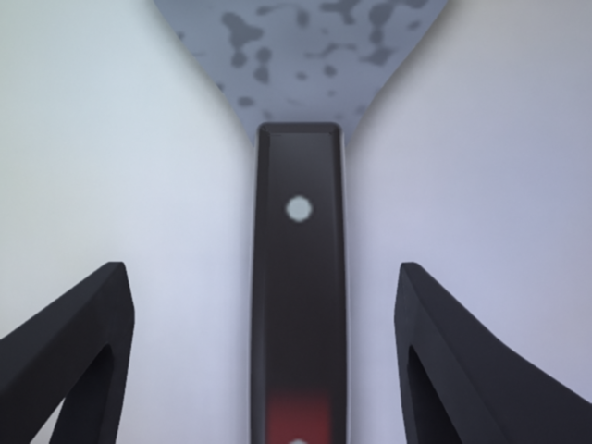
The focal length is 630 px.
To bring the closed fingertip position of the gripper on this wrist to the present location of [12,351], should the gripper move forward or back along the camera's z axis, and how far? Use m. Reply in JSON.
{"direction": "back", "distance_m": 0.038}

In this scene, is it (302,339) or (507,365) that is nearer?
(507,365)

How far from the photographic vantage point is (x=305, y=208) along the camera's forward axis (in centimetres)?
15.5

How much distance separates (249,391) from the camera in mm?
158

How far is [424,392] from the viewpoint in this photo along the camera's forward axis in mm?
103

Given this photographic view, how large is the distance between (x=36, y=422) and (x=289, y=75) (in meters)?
0.11

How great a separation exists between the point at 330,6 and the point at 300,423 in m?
0.10

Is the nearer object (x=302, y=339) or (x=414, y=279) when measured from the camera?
(x=414, y=279)

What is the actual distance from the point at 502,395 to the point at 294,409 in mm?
94

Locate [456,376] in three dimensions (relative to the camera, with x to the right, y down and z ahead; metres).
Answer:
(0.020, 0.019, 0.077)

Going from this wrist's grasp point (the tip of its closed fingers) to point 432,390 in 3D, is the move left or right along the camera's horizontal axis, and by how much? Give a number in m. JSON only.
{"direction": "right", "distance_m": 0.028}

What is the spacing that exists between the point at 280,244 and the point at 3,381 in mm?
90

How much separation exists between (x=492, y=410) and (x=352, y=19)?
0.12 m

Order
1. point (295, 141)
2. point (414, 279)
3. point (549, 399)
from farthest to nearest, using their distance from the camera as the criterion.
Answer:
point (295, 141) > point (414, 279) > point (549, 399)

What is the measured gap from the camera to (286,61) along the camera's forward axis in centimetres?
16.2

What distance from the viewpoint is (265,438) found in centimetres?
15.6

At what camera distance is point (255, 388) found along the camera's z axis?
0.16 metres

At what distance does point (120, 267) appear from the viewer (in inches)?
4.32

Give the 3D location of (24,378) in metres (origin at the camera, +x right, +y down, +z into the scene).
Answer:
(-0.032, 0.018, 0.074)

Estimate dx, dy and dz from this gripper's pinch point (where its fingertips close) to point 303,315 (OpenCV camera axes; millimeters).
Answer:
(8, 11, 39)

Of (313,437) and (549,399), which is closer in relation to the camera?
(549,399)

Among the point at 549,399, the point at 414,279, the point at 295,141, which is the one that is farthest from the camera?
the point at 295,141

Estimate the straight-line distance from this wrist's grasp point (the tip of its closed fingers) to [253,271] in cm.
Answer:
4.1

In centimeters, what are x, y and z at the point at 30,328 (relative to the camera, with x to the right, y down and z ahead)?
(-3.5, 1.4, 8.4)

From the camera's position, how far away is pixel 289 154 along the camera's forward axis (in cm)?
15.5

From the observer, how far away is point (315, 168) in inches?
6.11

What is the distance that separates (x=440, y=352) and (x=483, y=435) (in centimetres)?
1.7
